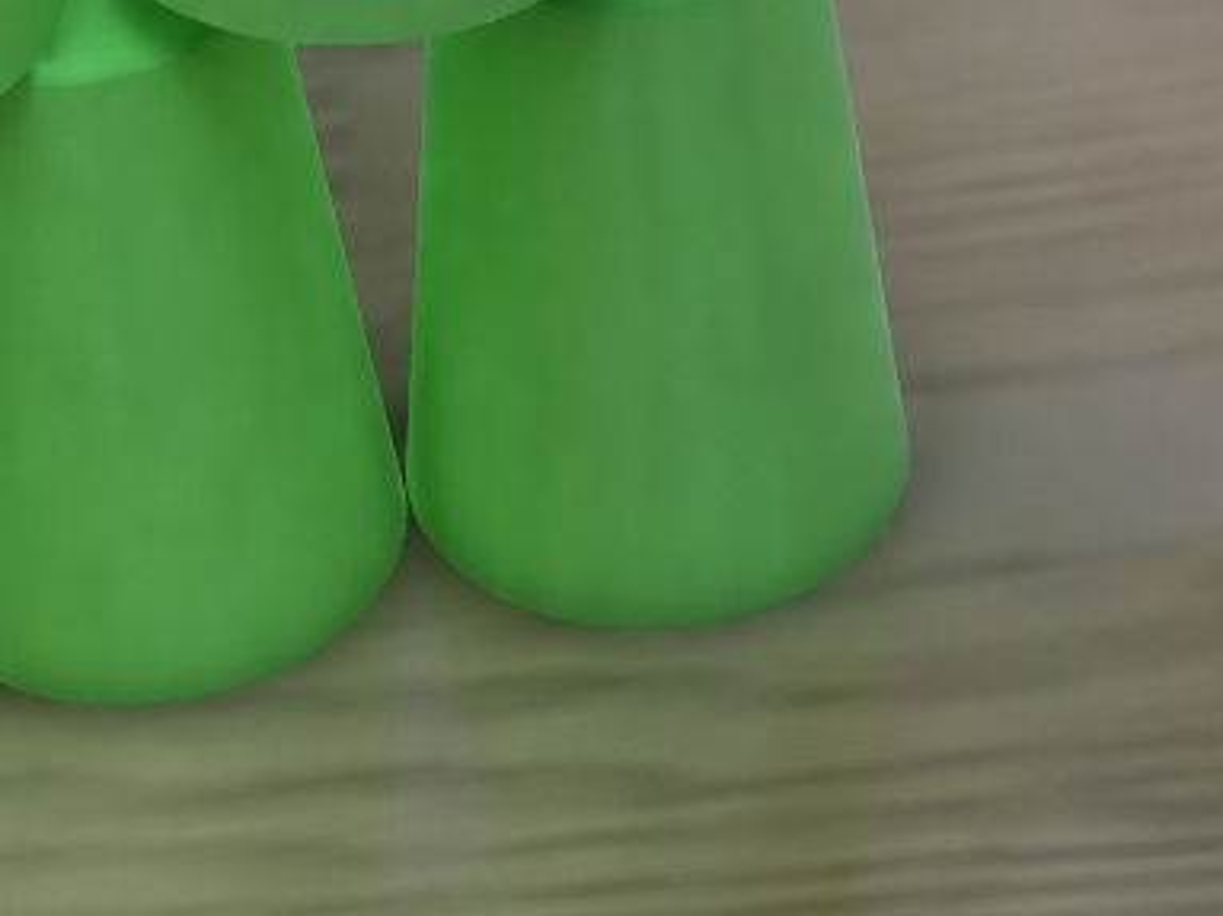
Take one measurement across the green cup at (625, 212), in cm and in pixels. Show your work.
Real size: about 5.3 cm
Edges: (415, 248), (862, 173)
Size in the image = sqrt((862 - 415)^2 + (248 - 173)^2) = 453 px
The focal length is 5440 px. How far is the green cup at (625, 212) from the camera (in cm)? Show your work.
Distance from the camera = focal length * real size / size in the image = 5440 * 5.3 / 453 = 63.6 cm
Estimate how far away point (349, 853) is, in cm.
61.3
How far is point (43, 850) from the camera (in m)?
0.615
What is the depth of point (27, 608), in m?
0.627
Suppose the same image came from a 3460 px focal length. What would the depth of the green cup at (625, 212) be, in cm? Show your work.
Distance from the camera = focal length * real size / size in the image = 3460 * 5.3 / 453 = 40.5 cm
